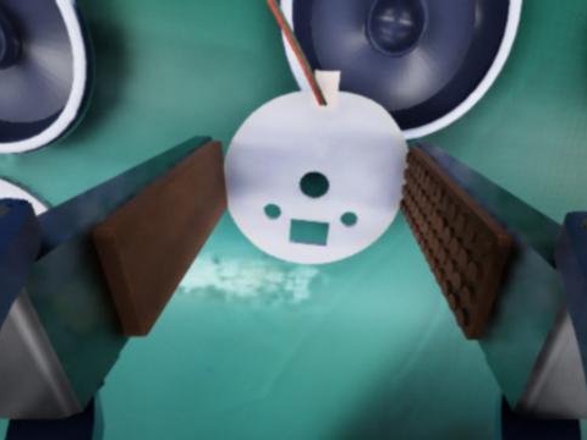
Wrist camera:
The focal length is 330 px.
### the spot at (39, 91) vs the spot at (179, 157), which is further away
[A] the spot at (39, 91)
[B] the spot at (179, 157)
A

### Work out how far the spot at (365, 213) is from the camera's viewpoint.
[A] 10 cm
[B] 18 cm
A

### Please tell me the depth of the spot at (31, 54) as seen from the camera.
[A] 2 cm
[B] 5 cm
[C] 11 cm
C

